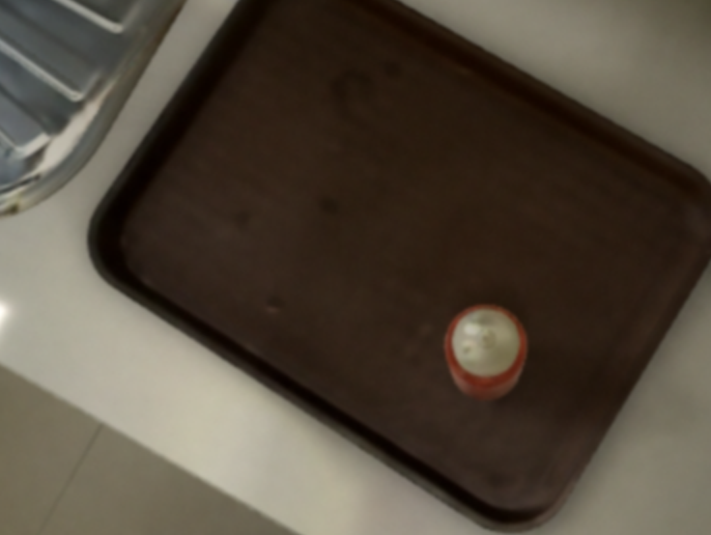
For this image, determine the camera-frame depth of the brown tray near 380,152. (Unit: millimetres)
approx. 829mm
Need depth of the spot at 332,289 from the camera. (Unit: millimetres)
approx. 813mm
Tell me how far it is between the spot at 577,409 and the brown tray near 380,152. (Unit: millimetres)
approx. 247mm
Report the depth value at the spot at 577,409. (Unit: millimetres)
approx. 774mm
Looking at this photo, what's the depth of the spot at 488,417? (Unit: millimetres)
approx. 781mm
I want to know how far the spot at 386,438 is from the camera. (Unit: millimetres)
approx. 779mm
